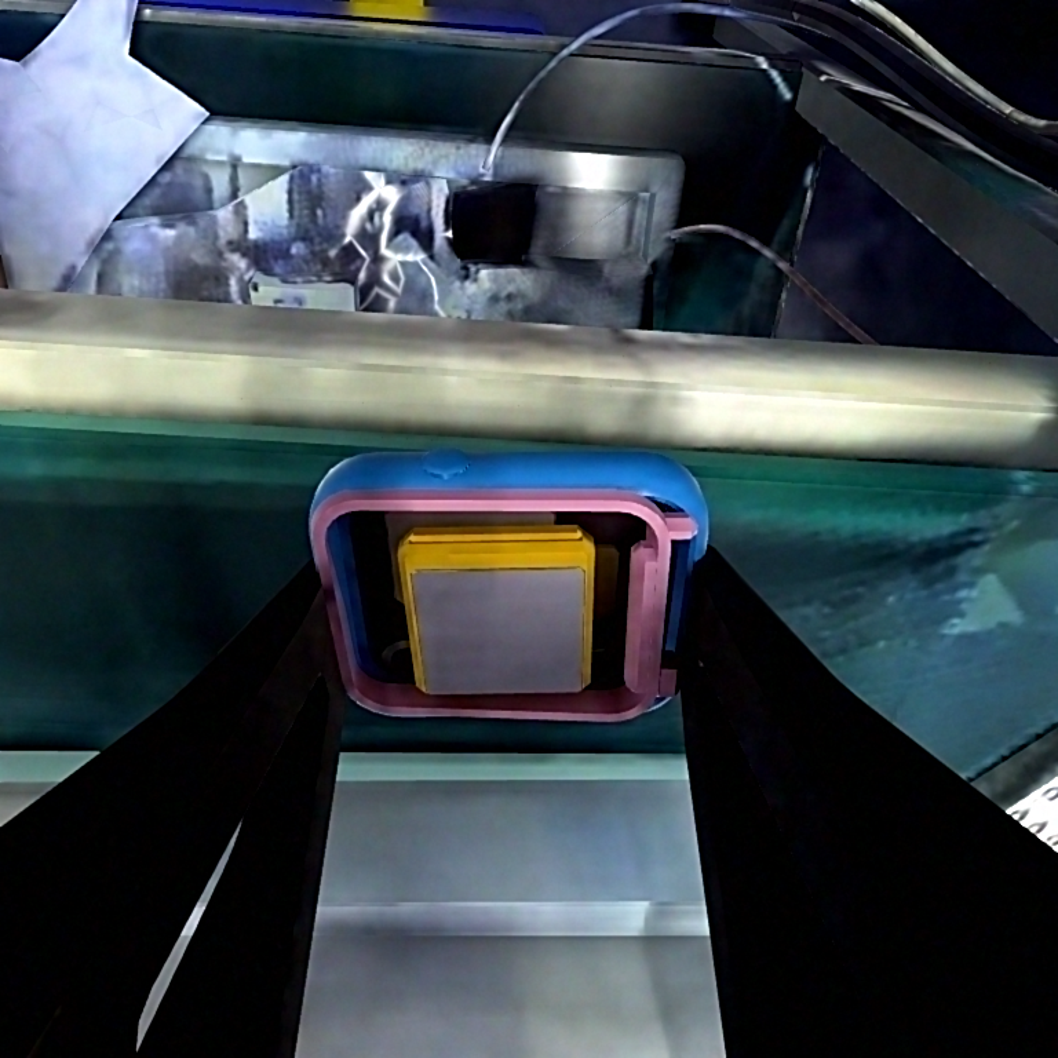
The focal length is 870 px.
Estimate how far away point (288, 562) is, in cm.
16.8
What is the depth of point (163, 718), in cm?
7.5
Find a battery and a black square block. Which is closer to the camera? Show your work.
Battery: pixel (517, 604), depth ~ 10.3 cm
Black square block: pixel (493, 212), depth ~ 50.3 cm
Compare the depths: 10.3 < 50.3
Closer to the camera: battery
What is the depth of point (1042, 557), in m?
0.167
